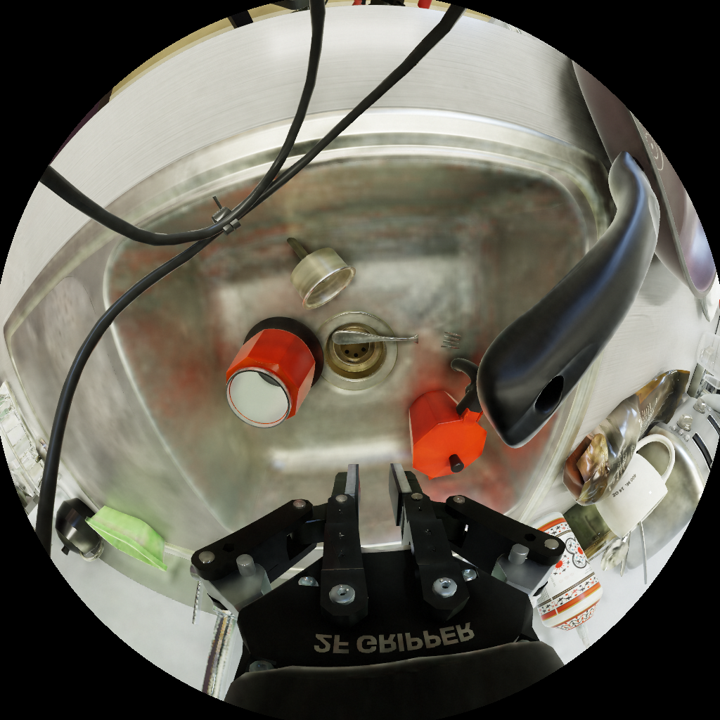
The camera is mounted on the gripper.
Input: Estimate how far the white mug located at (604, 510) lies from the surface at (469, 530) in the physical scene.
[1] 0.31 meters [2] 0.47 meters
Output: [1] 0.31 meters
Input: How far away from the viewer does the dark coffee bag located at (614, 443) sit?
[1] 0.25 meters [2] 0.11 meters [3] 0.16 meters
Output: [3] 0.16 meters
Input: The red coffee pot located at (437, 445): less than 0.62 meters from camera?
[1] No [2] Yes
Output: [2] Yes
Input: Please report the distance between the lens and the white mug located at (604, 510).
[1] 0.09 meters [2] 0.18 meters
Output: [2] 0.18 meters
